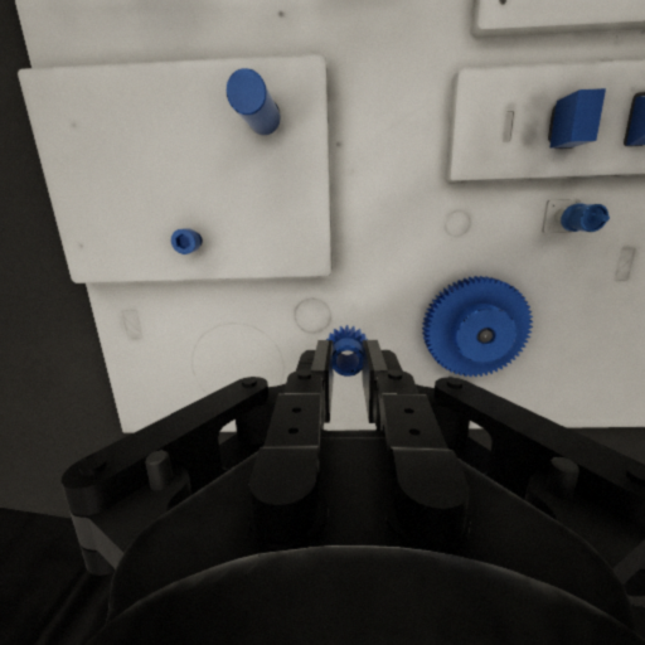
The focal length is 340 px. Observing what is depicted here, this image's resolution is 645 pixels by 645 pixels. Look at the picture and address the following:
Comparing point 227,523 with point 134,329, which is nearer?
point 227,523

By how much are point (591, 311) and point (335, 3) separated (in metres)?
0.222

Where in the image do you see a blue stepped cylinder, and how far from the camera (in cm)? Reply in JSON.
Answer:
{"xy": [577, 212], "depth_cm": 17.0}

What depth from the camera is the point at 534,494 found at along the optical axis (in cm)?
7.6

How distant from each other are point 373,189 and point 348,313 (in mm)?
73

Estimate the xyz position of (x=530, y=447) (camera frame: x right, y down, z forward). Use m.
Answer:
(0.051, 0.030, 0.083)

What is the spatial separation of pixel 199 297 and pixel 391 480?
0.175m

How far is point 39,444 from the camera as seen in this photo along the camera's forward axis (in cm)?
25.9

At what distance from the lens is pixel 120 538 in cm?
6.7

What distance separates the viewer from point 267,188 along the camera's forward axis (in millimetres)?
179

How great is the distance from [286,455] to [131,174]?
0.586ft

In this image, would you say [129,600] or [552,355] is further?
[552,355]

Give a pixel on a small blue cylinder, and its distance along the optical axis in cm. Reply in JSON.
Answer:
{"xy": [190, 245], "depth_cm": 17.5}

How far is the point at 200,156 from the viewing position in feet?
0.575

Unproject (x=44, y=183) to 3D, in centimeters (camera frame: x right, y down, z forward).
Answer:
(-16.4, -8.2, 20.1)

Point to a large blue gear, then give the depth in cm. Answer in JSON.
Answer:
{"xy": [465, 315], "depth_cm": 19.4}

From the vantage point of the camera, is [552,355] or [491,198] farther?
[552,355]

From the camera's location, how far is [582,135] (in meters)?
0.158

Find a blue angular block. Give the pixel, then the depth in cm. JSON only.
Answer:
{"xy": [568, 122], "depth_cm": 16.0}

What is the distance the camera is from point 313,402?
9.2 centimetres

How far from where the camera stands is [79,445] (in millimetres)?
259

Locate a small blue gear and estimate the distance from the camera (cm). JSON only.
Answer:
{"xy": [343, 365], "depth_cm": 16.3}
